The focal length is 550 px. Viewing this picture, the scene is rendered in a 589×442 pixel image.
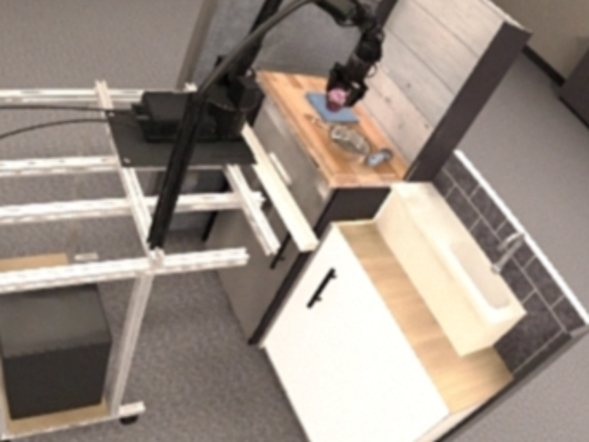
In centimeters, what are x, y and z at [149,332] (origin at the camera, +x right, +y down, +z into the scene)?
(-37.6, 28.4, 135.9)

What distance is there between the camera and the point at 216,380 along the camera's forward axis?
1.333 metres

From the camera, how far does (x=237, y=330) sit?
1.470 metres

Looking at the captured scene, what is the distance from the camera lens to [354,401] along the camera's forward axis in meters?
1.118

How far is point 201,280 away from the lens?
1548mm

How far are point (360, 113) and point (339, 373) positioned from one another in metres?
0.623

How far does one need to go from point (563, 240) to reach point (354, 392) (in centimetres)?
199.3

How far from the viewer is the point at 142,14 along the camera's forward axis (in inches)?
102.92

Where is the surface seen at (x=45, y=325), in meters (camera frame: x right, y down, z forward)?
(-0.438, 0.177, 0.881)

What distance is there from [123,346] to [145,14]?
2.202 meters

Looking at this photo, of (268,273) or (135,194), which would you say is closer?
(135,194)

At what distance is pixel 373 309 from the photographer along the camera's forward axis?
3.463 ft

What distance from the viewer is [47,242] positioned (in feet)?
4.689

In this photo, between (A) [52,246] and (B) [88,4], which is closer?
(A) [52,246]

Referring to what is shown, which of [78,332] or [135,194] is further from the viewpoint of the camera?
[78,332]

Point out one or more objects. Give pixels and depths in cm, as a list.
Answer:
- silver metal pan [351,145]: 118.3 cm
- white cabinet [337,375]: 116.5 cm

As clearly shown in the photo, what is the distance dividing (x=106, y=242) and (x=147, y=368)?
420 millimetres

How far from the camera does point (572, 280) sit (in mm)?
2375
